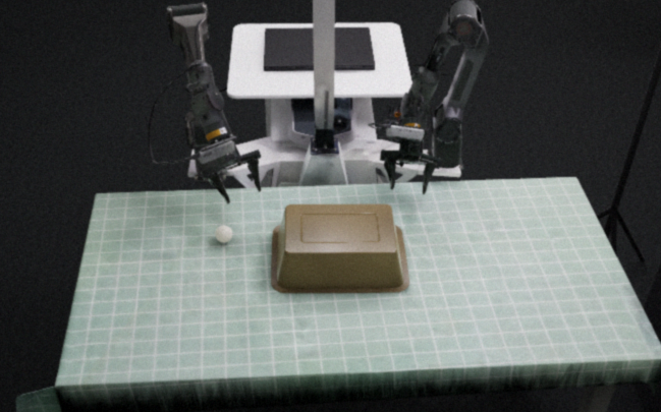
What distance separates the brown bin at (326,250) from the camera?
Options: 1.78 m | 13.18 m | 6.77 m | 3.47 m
1.78 m
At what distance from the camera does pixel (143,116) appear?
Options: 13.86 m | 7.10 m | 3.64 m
3.64 m
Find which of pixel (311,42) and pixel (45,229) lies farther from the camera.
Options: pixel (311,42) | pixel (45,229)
pixel (45,229)
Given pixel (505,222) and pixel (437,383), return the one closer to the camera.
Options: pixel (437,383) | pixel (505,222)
pixel (437,383)
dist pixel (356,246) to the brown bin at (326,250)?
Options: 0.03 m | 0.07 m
0.07 m
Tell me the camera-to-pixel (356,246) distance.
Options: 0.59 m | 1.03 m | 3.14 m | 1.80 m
1.80 m
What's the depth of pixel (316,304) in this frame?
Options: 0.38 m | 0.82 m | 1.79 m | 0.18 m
1.79 m
